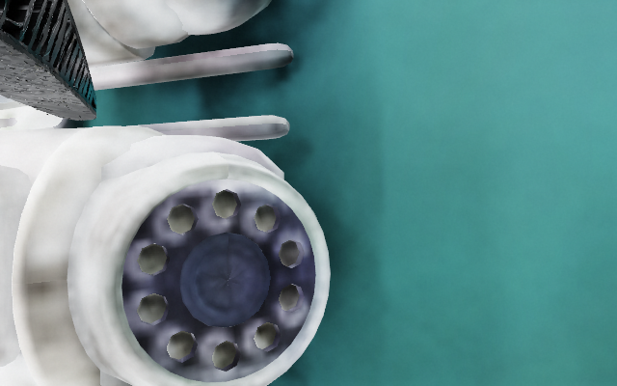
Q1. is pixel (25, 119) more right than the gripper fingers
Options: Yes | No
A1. No

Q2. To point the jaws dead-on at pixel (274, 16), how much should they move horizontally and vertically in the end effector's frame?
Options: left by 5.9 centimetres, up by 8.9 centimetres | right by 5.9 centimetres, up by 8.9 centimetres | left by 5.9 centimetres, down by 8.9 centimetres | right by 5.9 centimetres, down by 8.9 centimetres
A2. right by 5.9 centimetres, up by 8.9 centimetres

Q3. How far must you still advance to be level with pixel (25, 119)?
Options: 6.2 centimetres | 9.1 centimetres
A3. 6.2 centimetres

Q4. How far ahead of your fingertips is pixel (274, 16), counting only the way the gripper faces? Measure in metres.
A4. 0.006 metres.

